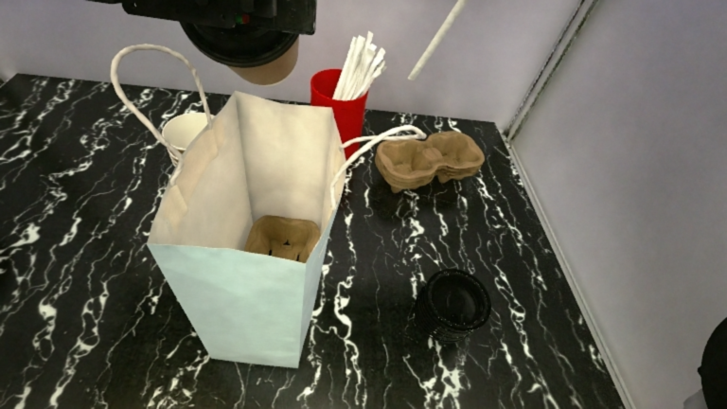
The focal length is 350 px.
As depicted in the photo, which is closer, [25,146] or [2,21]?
[25,146]

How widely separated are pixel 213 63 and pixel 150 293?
506mm

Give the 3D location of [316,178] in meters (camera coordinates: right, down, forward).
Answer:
(-0.065, -0.036, 0.479)

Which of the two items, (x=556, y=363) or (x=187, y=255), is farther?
(x=556, y=363)

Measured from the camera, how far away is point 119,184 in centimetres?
60.7

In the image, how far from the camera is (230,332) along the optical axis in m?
0.369

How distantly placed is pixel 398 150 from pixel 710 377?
573 mm

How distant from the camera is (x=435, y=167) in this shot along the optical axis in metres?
0.650

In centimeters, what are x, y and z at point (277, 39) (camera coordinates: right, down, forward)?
(-6.2, -11.9, 25.0)

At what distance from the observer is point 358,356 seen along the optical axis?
479 mm

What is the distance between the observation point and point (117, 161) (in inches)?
25.15

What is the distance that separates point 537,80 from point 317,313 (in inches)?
28.09

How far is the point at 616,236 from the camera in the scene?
1.929 feet

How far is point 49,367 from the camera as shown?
41.9cm

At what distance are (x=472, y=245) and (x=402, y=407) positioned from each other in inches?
11.88

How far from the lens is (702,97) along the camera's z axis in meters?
0.469

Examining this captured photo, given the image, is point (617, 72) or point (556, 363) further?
point (617, 72)
